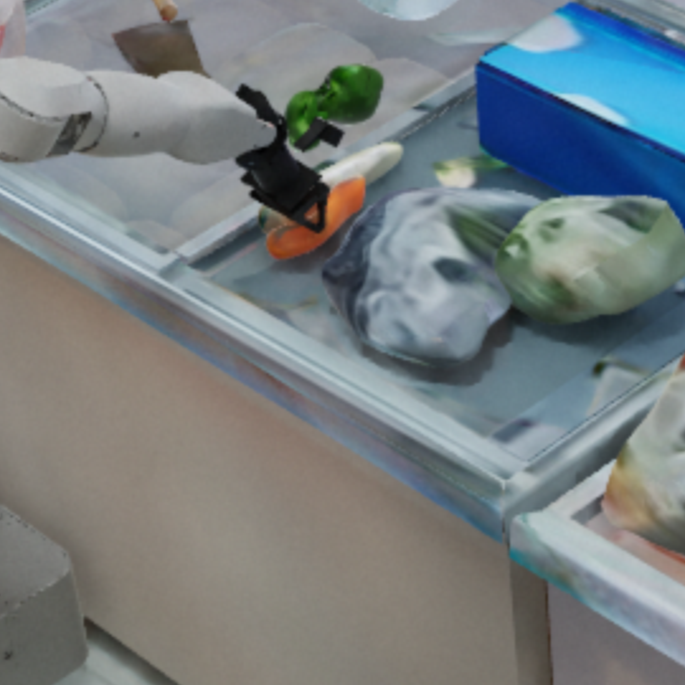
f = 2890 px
Out of the spot at (x=254, y=123) and the cleaver knife at (x=158, y=52), the one further from the camera is the cleaver knife at (x=158, y=52).
Straight-line distance, the orange carrot at (x=287, y=247) to the cleaver knife at (x=158, y=52): 1.9 feet.
From the lens, the orange carrot at (x=287, y=247) is about 12.8 feet away.
Relative to the camera, the spot at (x=600, y=298) sits at a depth of 11.9 feet.
